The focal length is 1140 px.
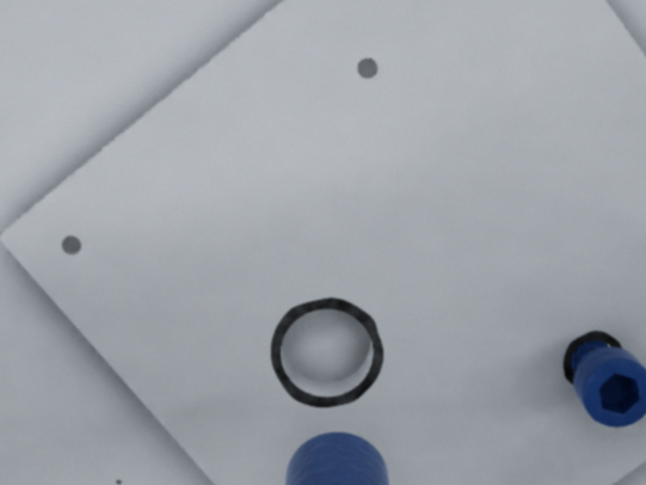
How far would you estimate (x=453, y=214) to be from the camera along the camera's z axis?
203 millimetres

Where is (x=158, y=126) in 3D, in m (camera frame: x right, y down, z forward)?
(-0.029, -0.020, 0.200)

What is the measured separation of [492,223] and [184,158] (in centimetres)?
5.6

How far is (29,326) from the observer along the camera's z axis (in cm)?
21.6

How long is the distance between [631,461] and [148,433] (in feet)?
0.302

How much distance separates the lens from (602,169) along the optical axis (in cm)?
20.2

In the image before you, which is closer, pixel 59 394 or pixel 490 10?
pixel 490 10

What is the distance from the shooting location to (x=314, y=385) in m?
0.216

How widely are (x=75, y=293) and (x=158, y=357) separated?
0.062 feet

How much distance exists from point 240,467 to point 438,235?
57 mm

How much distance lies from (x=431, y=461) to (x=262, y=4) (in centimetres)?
8.9

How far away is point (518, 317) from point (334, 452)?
6.0 centimetres

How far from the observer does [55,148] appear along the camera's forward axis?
20.9 centimetres

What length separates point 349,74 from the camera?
0.651ft

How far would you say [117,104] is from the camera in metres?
0.208

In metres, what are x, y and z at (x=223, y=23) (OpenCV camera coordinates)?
(-0.018, -0.039, 0.205)

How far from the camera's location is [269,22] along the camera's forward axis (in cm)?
19.7

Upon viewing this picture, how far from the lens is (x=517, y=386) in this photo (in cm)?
21.0

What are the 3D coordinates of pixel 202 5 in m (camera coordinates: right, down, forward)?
(-0.021, -0.042, 0.204)
